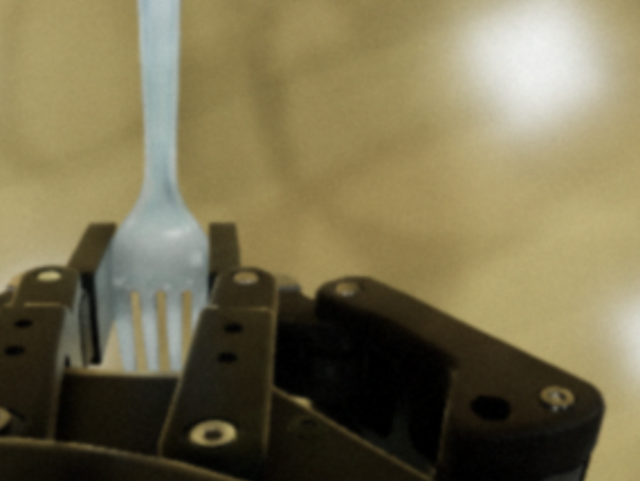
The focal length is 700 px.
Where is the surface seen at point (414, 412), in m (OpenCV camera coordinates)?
(0.016, 0.028, 0.113)

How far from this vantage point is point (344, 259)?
0.738 feet

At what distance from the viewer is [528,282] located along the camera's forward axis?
0.230 m

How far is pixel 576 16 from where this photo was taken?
0.703ft

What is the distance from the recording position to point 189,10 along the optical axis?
20.7cm

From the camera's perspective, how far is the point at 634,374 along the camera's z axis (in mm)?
240

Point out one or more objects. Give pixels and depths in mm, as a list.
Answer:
- utensil (160, 241): 161 mm

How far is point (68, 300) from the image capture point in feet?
0.377

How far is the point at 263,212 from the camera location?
220mm

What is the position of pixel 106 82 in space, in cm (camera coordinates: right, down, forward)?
(-6.7, -5.0, 21.0)

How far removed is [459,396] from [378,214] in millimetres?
133

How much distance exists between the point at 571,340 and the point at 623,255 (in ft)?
0.112

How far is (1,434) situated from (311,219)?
158 mm

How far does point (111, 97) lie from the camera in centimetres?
21.1
